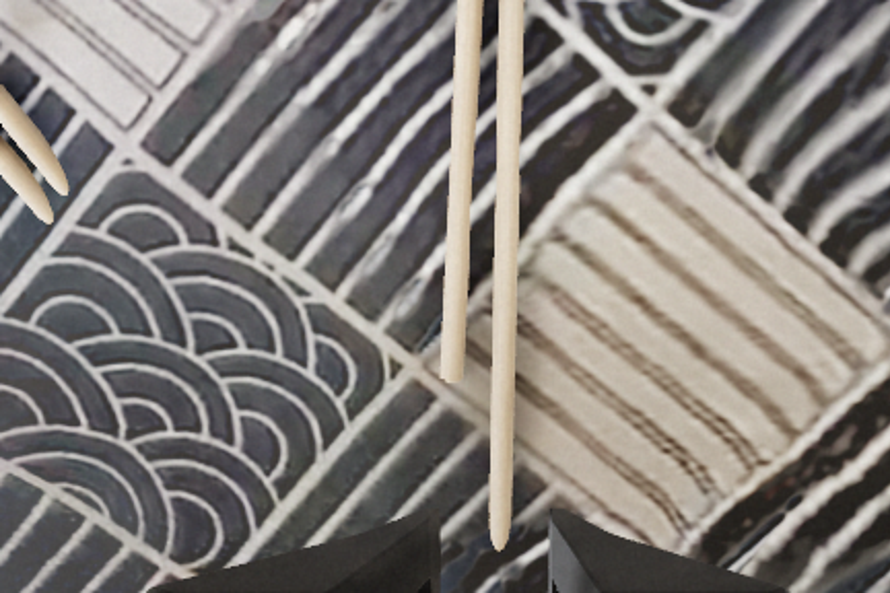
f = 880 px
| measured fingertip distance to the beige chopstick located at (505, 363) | 4.5 cm |
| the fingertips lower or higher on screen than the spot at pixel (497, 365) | Lower |
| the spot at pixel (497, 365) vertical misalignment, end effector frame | Up: 2.0 cm |
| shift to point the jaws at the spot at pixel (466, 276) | Left: 0.7 cm, up: 4.0 cm |
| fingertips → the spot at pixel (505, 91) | 8.9 cm |
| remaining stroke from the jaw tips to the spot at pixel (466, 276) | 4.2 cm |
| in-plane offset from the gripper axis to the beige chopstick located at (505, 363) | Right: 0.1 cm, up: 2.1 cm |
